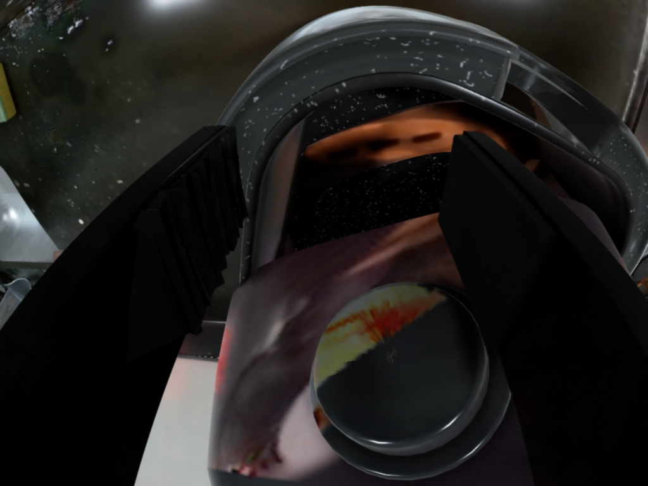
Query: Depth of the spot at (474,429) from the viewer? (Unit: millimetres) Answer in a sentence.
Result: Seen from the camera, the spot at (474,429) lies at a depth of 70 mm.
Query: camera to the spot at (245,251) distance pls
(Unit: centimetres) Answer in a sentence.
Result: The spot at (245,251) lies at roughly 15.1 cm from the camera.
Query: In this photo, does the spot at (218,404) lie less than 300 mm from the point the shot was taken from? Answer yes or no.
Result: yes
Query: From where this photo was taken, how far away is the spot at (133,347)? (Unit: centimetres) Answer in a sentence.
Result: In camera coordinates, the spot at (133,347) has a depth of 3.9 cm.
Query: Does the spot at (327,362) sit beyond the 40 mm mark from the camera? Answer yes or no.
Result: yes
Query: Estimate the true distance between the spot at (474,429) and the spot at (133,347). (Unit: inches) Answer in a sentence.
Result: From the spot at (474,429) to the spot at (133,347) it is 3.3 in.
